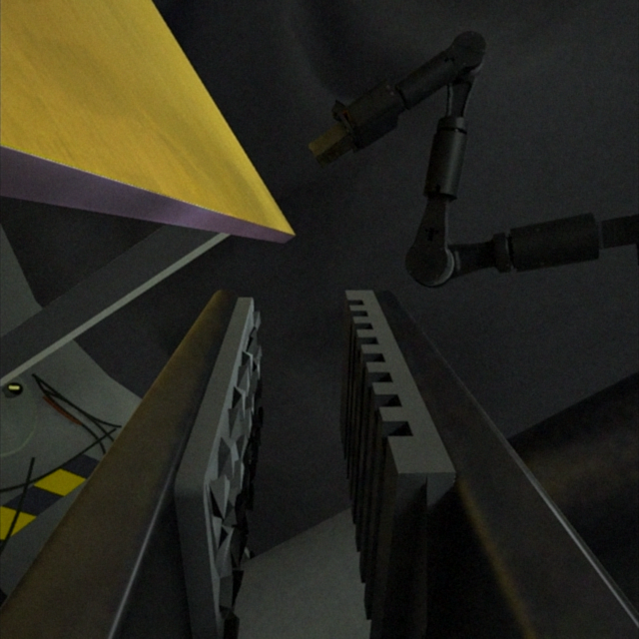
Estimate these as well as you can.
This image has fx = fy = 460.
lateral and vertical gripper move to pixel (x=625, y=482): Right 8.8 in, down 7.6 in
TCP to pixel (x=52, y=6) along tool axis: 10.3 in
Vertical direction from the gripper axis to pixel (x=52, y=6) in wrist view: Up
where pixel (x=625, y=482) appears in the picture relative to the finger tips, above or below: Below
